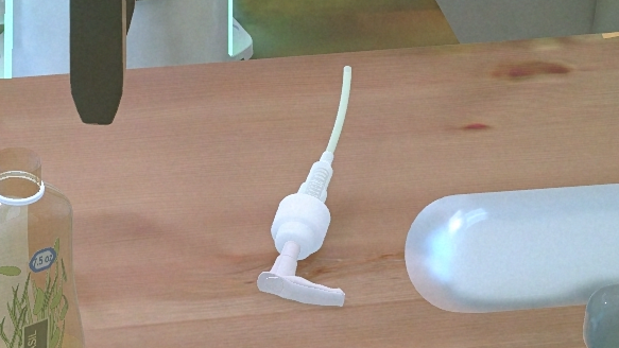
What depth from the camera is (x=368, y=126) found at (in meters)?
1.76

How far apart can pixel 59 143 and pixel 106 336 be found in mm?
173

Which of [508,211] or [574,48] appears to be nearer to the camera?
[508,211]

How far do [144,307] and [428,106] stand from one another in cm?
25.1

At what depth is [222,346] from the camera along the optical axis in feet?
5.21

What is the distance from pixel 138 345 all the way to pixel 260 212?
13.5cm

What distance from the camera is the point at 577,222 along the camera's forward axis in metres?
0.78

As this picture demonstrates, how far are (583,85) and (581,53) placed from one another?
0.03 meters

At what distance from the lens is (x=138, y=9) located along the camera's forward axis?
6.558ft

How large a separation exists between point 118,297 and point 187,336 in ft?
0.15

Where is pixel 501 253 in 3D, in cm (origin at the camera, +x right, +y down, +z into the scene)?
(4.6, 1.9, 77.8)

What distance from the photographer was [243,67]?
1806 mm

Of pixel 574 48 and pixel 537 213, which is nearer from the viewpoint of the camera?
pixel 537 213

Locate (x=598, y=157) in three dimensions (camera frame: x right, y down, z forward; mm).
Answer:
(155, -9, 1757)

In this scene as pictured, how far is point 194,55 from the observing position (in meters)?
2.04

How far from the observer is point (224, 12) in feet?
6.77

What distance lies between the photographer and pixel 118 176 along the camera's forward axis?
1706 millimetres

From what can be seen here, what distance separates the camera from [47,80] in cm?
177.9

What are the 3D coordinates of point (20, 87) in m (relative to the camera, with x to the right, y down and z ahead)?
(-0.157, -0.047, 1.771)
